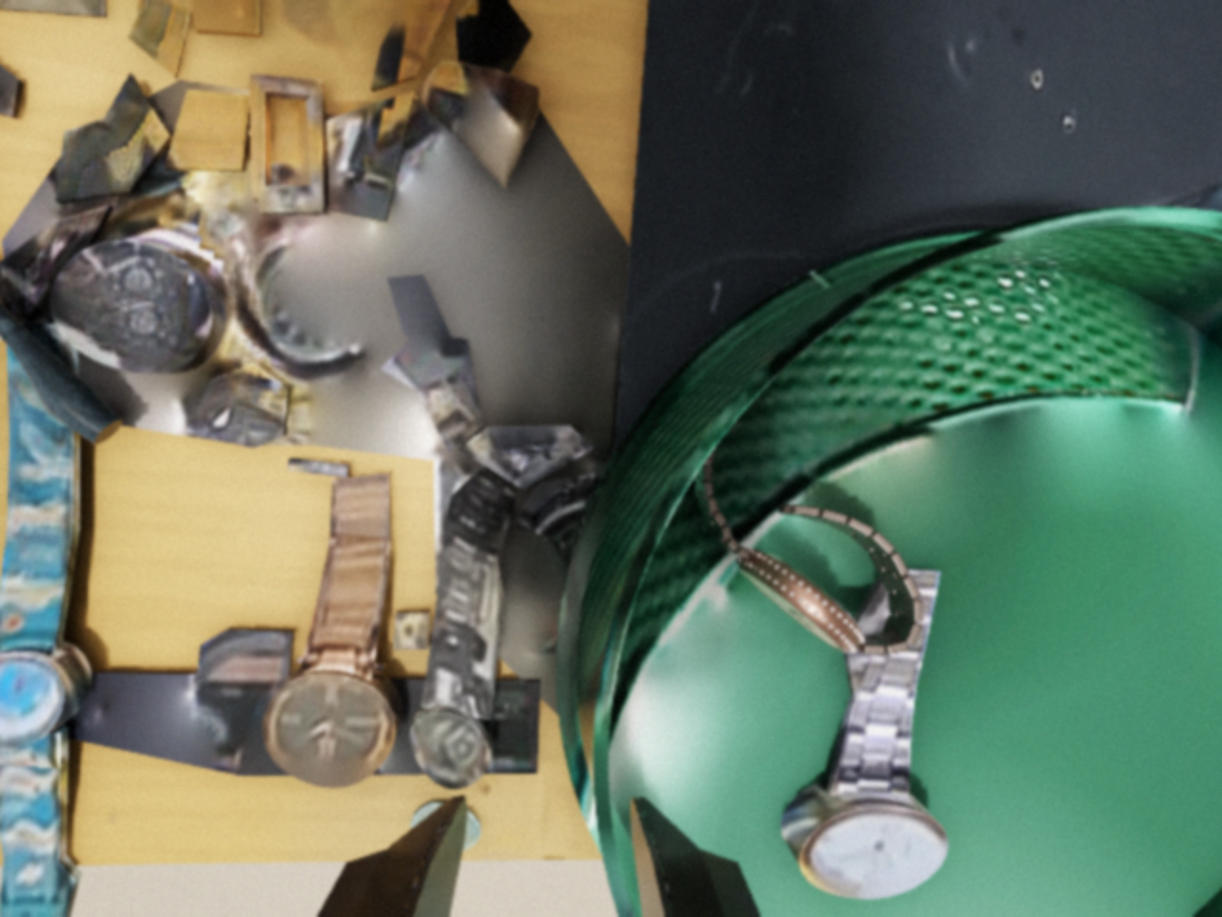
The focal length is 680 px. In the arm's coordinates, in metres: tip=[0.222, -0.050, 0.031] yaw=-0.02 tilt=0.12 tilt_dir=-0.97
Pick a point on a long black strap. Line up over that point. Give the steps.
Long black strap: at (168, 707)
Going straight down, the gripper lands at: (537, 656)
Error right in the picture ≈ -0.111 m
Error up in the picture ≈ -0.012 m
Picture right, in the arm's axes = (cos(yaw), sin(yaw)) = (cos(-0.02), sin(-0.02)) = (1.000, -0.020)
Picture up, in the arm's axes = (-sin(yaw), cos(yaw)) = (0.020, 1.000)
Move = error right × picture right + error up × picture up = -0.111 × (1.000, -0.020) + (-0.012) × (0.020, 1.000) = (-0.111, -0.010) m
New position = tip + move = (0.222, -0.050) + (-0.111, -0.010) = (0.111, -0.060) m
Distance to move = √((-0.111)² + (-0.010)²) = 0.111 m
Lined up already (within 0.02 m)? 0.111 ≥ 0.02, so no
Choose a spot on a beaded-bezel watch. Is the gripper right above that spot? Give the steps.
Beaded-bezel watch: at (902, 600)
Going straight down, the gripper lands at: (537, 656)
Error right in the picture ≈ 0.101 m
Error up in the picture ≈ 0.024 m
Picture right, in the arm's axes = (cos(yaw), sin(yaw)) = (cos(-0.02), sin(-0.02)) = (1.000, -0.020)
Picture up, in the arm's axes = (-sin(yaw), cos(yaw)) = (0.020, 1.000)
Move = error right × picture right + error up × picture up = 0.101 × (1.000, -0.020) + 0.024 × (0.020, 1.000) = (0.101, 0.022) m
New position = tip + move = (0.222, -0.050) + (0.101, 0.022) = (0.323, -0.028) m
Distance to move = √(0.101² + 0.022²) = 0.103 m
Lined up (within 0.02 m)? 0.103 ≥ 0.02, so no
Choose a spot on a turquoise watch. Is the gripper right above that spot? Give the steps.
Turquoise watch: at (25, 780)
Going straight down, the gripper lands at: (537, 656)
Error right in the picture ≈ -0.149 m
Error up in the picture ≈ -0.031 m
Picture right, in the arm's axes = (cos(yaw), sin(yaw)) = (cos(-0.02), sin(-0.02)) = (1.000, -0.020)
Picture up, in the arm's axes = (-sin(yaw), cos(yaw)) = (0.020, 1.000)
Move = error right × picture right + error up × picture up = -0.149 × (1.000, -0.020) + (-0.031) × (0.020, 1.000) = (-0.150, -0.028) m
New position = tip + move = (0.222, -0.050) + (-0.150, -0.028) = (0.072, -0.078) m
Distance to move = √((-0.150)² + (-0.028)²) = 0.153 m
Lined up (within 0.02 m)? 0.153 ≥ 0.02, so no
